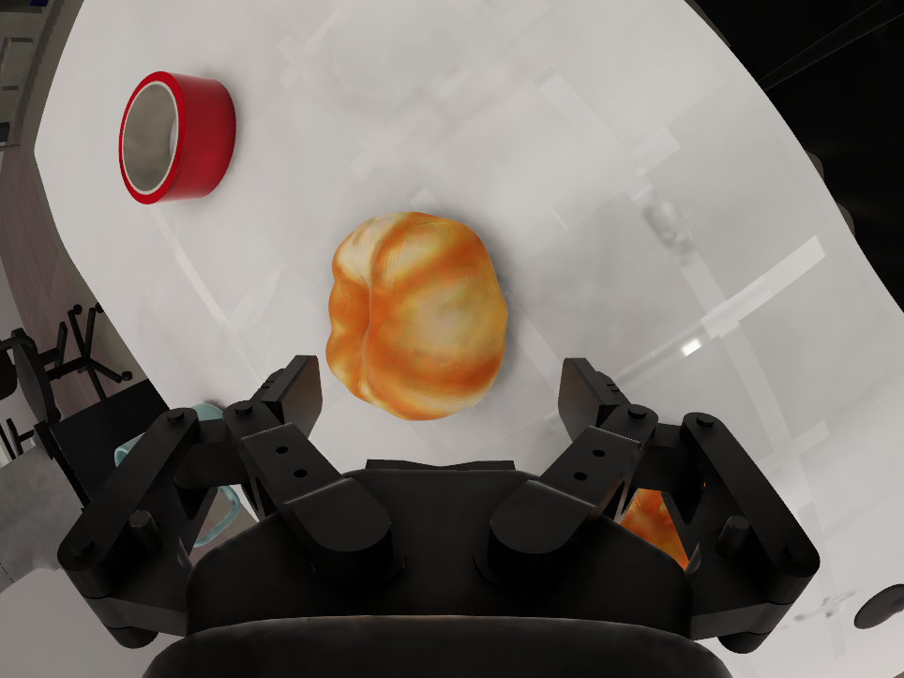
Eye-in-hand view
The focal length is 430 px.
Question: Q: lateral offset of the red tape at (150, 115) from the end effector's fingertips. Give it in centimeters. Number only. Count left as positive.
Answer: +22.2

Question: Q: lateral offset of point (769, 270) from the end effector's fingertips. Give it in centimeters. Number only. Count left as positive.
Answer: -16.0

Question: Q: lateral offset of point (819, 389) from the end effector's fingertips. Give it in centimeters. Number only. Count left as positive.
Answer: -20.5

Question: Q: lateral offset of point (696, 101) from the end effector's fingertips. Give it in centimeters. Number only. Count left as positive.
Answer: -12.0

Question: Would the hand remain short of the red tape at (150, 115) following a 22 cm forward move along its axis? True or false?
Answer: false

Question: would 6 cm of forward travel leave the gripper short of point (696, 101)
True or false?
Answer: false

Question: How far do you have to raise or lower the gripper, in its own frame, to point straight at point (696, 101), in centimeters? Number only. Positive means down.
Answer: -11.6

